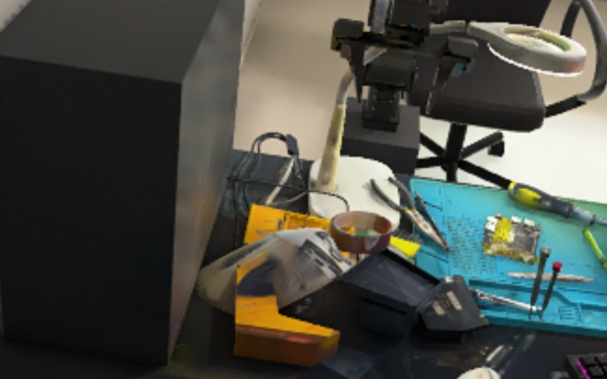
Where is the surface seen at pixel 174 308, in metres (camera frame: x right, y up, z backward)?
(-0.147, -0.135, -1.045)

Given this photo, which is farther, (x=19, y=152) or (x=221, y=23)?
(x=221, y=23)

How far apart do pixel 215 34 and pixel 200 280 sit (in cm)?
34.3

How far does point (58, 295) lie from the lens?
40.23 inches

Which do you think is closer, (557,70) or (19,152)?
(19,152)

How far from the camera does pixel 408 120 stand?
157.6 centimetres

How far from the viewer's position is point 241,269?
3.804 ft

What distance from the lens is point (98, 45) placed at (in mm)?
885

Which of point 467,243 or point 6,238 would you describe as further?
point 467,243

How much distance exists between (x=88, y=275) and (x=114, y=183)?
0.132 metres

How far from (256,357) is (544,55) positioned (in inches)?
20.51

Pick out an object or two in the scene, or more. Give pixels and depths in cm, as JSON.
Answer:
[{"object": "orange box", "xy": [292, 344], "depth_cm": 107.4}, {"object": "computer tower", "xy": [155, 84], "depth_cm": 84.7}]

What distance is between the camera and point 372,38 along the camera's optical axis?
1142mm

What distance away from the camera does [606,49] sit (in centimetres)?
208.2

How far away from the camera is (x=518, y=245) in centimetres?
130.9

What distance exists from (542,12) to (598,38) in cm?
34.6

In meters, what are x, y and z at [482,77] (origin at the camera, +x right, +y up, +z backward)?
(0.452, 0.282, -2.234)

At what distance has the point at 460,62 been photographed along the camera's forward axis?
1.118m
